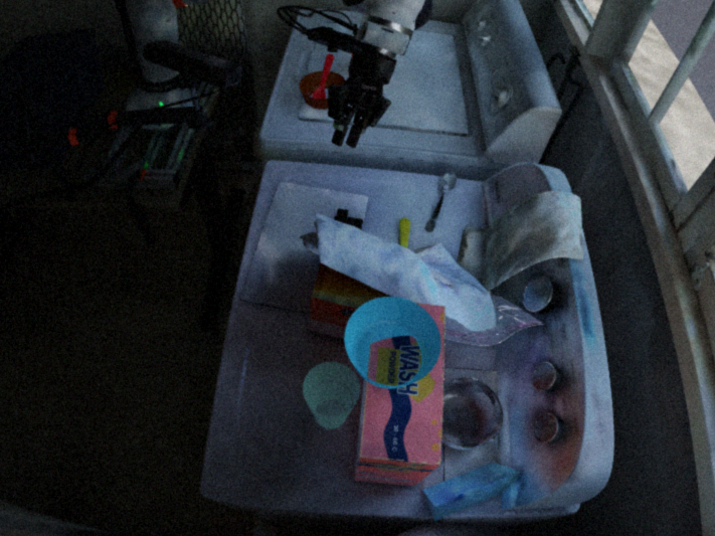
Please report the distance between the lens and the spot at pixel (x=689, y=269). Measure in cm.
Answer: 78.4 cm.
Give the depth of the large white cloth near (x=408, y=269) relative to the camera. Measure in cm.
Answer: 78.6 cm.
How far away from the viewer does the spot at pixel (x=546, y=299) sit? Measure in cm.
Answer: 78.1 cm.
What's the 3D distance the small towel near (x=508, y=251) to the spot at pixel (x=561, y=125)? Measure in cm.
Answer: 65.7 cm.
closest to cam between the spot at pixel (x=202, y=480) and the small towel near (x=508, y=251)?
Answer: The spot at pixel (x=202, y=480).
